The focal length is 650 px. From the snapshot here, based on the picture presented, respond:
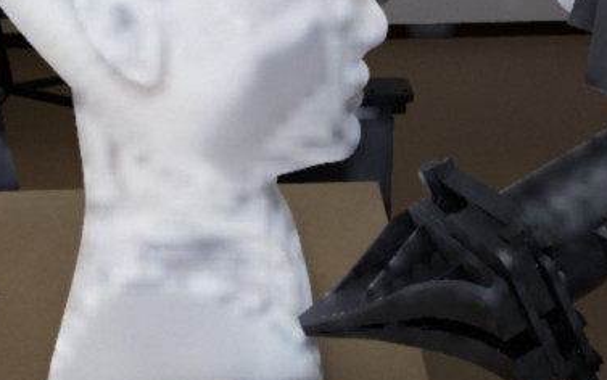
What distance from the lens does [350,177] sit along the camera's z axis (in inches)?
30.24

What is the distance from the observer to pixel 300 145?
359mm

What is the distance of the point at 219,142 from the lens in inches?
13.08

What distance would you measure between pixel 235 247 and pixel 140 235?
5.0 centimetres

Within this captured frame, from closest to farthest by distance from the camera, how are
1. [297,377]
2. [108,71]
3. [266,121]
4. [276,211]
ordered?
[108,71], [266,121], [297,377], [276,211]

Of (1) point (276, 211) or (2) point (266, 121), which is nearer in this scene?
(2) point (266, 121)

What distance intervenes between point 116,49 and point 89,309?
5.07 inches

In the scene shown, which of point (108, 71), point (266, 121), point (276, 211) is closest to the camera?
point (108, 71)

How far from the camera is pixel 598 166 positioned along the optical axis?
26.9 centimetres

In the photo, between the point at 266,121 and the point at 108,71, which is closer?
the point at 108,71

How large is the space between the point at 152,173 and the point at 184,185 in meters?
0.018

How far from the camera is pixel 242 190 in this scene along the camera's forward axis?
35.8 cm

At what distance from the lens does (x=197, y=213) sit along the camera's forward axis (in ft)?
1.139

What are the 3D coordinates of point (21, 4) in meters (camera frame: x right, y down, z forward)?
(-0.125, -0.083, 0.292)

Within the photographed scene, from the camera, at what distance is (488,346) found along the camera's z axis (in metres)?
0.255

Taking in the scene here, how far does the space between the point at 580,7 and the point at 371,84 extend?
51.6 cm

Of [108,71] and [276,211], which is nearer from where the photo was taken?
[108,71]

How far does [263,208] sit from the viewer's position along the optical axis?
14.72 inches

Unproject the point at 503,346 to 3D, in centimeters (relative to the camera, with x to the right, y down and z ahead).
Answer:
(7.6, 6.0, 25.0)

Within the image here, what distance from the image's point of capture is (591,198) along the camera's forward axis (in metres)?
0.263

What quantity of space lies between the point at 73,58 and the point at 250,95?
83mm

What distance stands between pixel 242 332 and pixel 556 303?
0.529 feet

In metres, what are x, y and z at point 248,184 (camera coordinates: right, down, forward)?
(-0.030, -0.003, 0.359)
